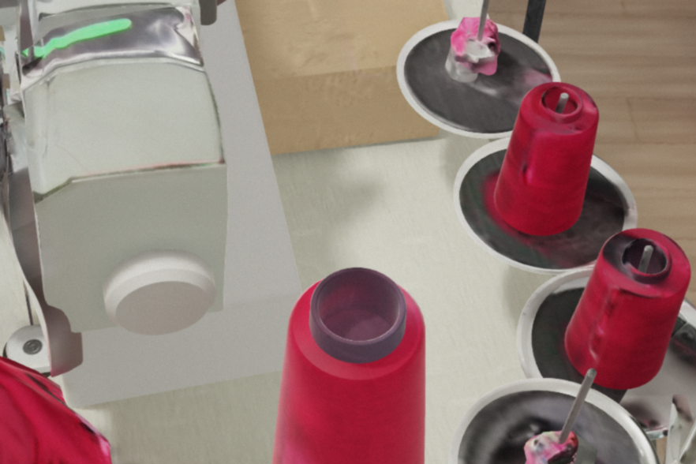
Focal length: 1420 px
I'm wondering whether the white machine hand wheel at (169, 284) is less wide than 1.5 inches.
Nope
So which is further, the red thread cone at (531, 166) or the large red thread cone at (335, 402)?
red thread cone
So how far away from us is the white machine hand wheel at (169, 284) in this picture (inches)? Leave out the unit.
31.6
